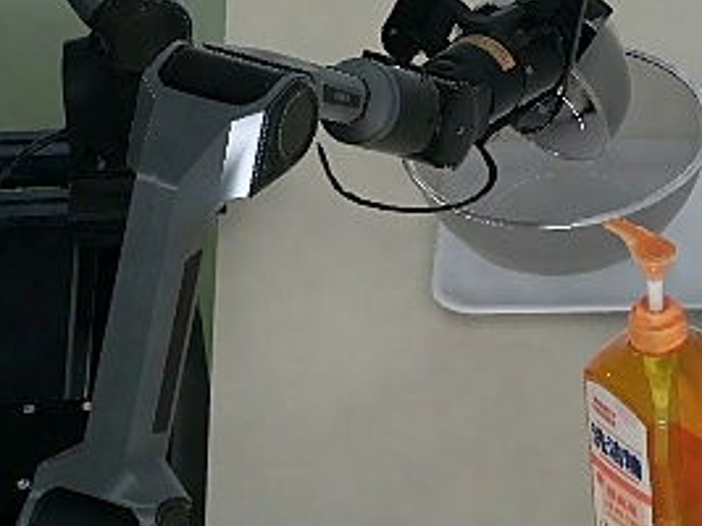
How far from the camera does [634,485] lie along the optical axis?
4058 millimetres

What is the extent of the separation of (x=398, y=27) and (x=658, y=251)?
41.3 cm

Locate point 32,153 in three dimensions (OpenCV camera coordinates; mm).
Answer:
(-226, -77, 4576)

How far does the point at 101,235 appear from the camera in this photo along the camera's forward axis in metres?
4.527

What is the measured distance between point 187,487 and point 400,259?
0.712ft

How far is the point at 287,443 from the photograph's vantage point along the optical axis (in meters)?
4.327

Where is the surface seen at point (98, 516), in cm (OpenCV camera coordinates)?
(-15.5, 15.6, 396.8)

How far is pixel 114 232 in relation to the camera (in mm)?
4527

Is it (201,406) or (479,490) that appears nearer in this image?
(479,490)

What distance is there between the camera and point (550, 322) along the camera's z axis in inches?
173.57

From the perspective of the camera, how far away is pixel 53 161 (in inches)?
180.25

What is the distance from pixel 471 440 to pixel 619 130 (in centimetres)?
25.2

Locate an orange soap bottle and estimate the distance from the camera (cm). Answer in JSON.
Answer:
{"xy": [674, 398], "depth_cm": 401.2}

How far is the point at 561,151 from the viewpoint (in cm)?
445.8

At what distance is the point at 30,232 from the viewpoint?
4.521 m

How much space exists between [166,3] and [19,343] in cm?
25.3
